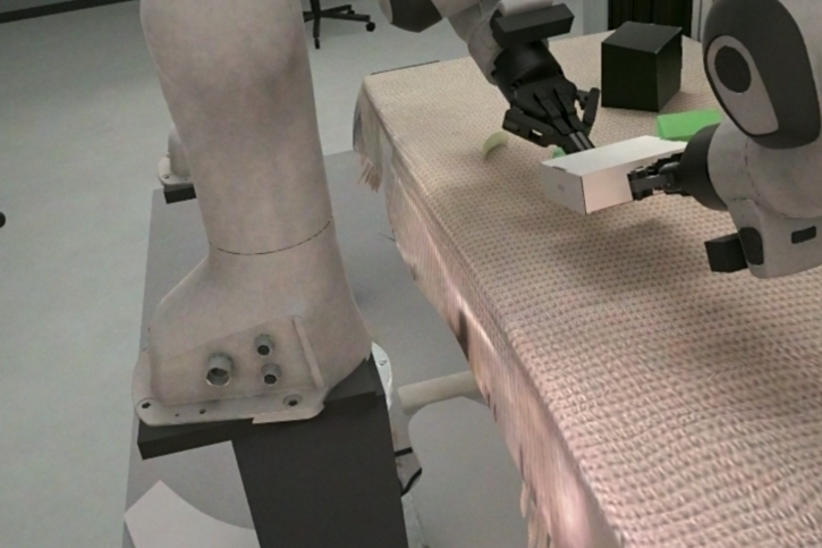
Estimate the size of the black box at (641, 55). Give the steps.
Physical size ≈ 13.8 cm
Endpoints: (638, 111), (643, 23)
Size in pixels = √((643 - 638)² + (111 - 23)²) = 88 px
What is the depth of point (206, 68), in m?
0.499
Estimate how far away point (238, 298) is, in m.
0.659
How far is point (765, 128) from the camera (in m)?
0.515
